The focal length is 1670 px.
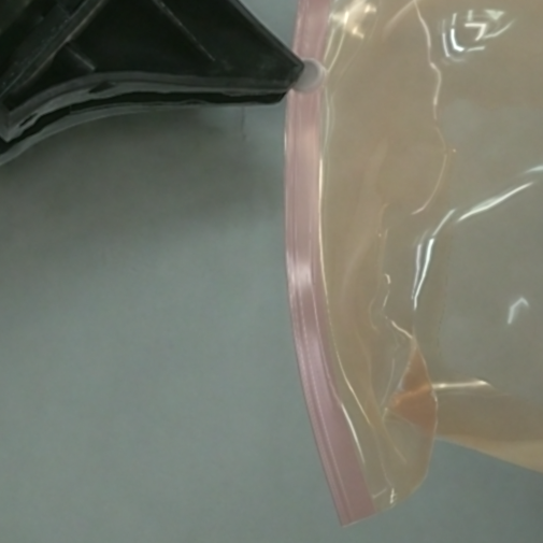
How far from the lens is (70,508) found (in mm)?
624

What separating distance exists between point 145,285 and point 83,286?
0.97 inches

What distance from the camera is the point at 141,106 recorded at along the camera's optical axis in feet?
2.131

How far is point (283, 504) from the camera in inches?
24.73

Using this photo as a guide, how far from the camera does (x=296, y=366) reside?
0.647m

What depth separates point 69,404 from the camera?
0.637 m

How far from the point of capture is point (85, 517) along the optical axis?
2.043ft

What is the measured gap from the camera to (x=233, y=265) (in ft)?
2.167

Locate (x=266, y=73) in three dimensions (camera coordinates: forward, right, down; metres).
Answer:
(0.640, -0.002, -0.076)

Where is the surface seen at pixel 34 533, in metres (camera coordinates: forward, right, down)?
(0.619, -0.088, 0.098)

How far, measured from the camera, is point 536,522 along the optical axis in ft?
2.070

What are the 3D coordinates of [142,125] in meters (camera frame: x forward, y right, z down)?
(0.680, -0.053, -0.060)

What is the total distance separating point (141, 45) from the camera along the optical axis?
62.9cm
